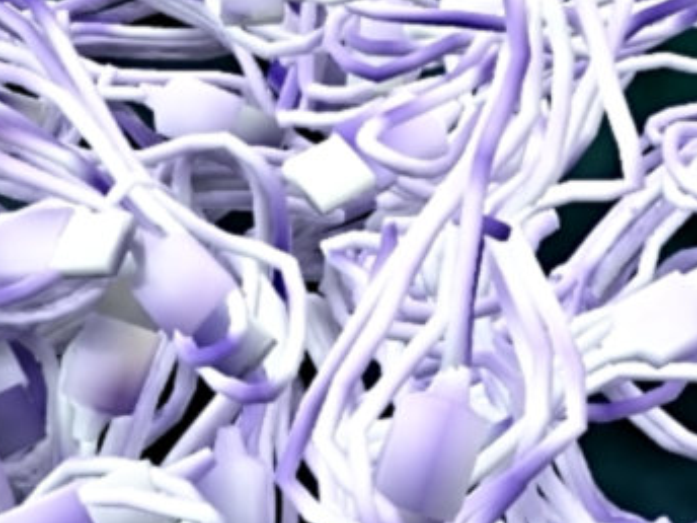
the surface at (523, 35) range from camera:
187 mm
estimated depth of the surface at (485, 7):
248 mm
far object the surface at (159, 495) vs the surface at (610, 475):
the surface at (610, 475)
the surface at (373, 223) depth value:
241 mm
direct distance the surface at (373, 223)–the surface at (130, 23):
107 mm
